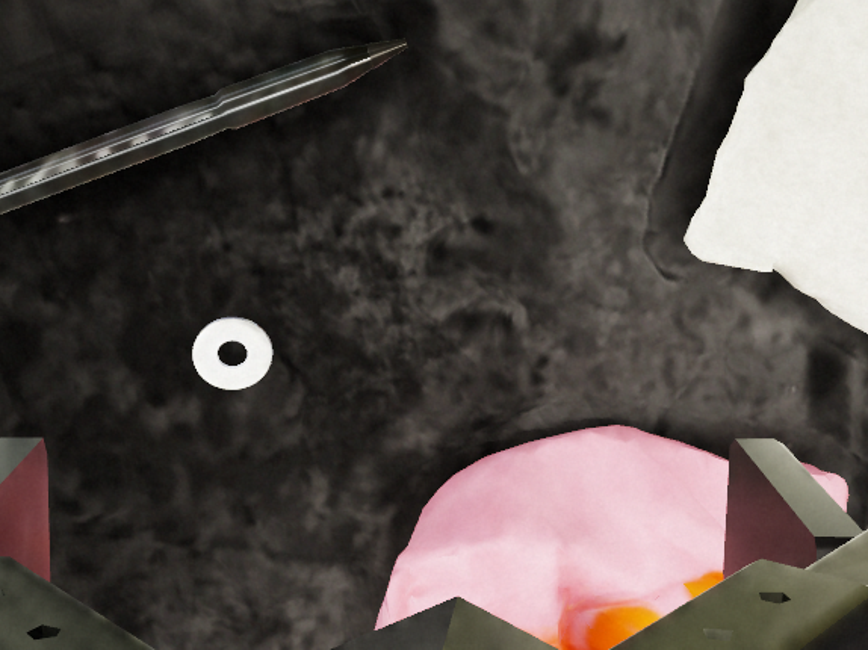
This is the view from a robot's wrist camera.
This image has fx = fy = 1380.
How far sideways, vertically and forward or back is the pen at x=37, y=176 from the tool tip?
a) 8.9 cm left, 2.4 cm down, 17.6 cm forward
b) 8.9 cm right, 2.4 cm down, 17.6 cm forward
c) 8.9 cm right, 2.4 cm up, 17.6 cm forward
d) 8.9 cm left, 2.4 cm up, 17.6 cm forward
d)
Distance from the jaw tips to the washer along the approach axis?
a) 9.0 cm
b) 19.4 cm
b)
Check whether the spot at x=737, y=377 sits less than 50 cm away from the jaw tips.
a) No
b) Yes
b)
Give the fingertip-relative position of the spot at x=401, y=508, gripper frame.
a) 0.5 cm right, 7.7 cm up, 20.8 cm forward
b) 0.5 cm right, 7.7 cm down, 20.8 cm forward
b)
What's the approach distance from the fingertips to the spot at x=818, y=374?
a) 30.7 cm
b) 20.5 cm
b)
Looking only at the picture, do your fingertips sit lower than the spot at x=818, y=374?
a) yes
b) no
a)
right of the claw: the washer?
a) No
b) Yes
a)
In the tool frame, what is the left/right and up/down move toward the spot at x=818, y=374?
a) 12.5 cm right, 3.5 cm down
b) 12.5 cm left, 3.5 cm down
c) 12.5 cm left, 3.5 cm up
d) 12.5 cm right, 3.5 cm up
a)
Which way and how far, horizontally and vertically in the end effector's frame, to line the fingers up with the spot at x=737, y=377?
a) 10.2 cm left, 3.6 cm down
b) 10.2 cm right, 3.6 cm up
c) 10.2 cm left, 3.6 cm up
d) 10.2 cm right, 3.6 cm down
d)
